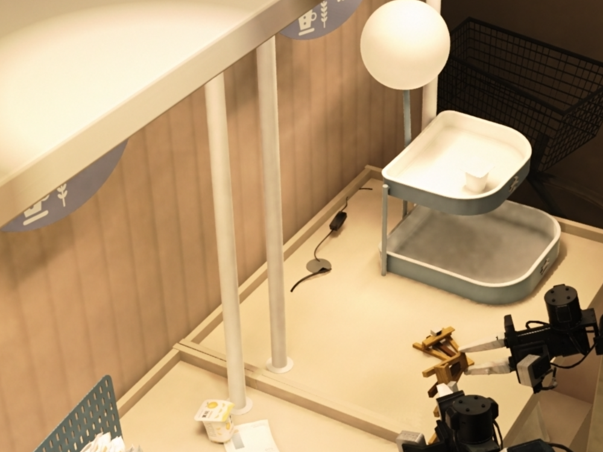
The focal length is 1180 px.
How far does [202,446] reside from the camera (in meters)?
2.264

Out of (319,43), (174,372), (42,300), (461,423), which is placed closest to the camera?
(461,423)

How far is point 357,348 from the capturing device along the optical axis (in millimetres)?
2502

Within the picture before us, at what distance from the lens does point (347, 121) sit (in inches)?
114.62

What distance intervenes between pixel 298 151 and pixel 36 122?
4.945 ft

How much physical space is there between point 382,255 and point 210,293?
1.351 feet

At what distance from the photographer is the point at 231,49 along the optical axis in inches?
56.86

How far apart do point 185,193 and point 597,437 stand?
68.58 inches

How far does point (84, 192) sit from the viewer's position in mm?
1852

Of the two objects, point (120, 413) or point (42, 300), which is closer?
point (42, 300)

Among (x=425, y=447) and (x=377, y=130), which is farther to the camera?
(x=377, y=130)

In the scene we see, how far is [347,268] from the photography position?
2.743 m

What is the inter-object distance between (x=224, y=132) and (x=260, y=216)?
26.25 inches

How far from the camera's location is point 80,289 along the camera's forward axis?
6.996 ft

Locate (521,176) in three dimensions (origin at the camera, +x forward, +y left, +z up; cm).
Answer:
(262.6, -49.0, 11.0)

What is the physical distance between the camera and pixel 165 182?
7.477ft

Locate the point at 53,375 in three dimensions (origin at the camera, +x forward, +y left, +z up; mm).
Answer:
(2131, 448, -270)
